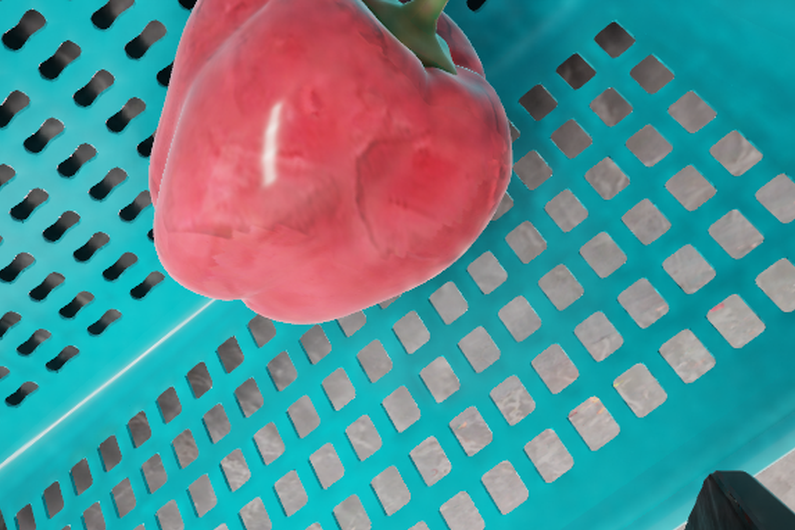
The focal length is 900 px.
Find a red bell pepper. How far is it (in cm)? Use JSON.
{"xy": [376, 197], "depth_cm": 15.7}
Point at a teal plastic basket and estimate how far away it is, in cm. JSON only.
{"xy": [661, 491], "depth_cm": 15.8}
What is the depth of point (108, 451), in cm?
26.1
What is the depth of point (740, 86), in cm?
17.8
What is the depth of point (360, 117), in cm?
14.5
